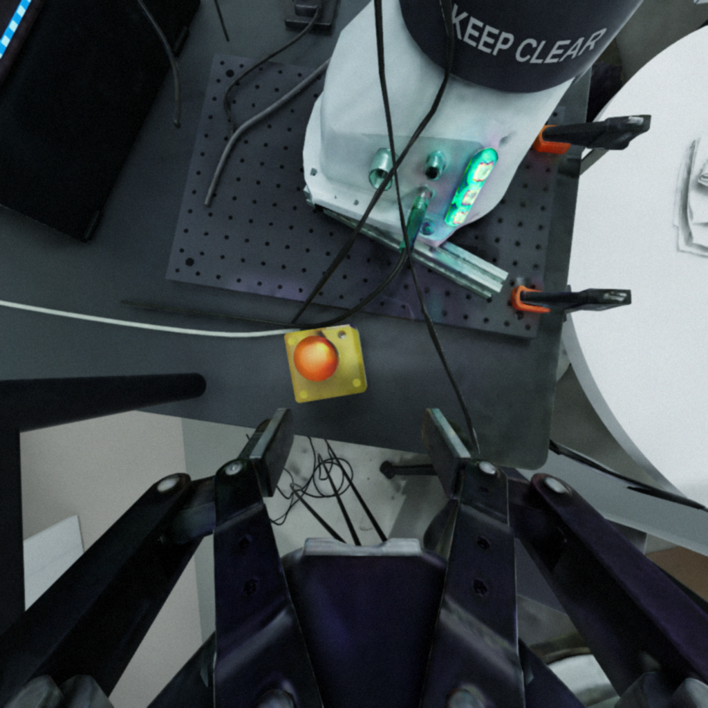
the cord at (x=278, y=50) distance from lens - 0.275 m
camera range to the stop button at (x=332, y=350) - 0.185 m
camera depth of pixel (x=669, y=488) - 0.329 m
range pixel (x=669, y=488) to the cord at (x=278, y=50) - 0.822 m
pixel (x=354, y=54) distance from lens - 0.158 m
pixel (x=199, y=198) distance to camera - 0.271 m
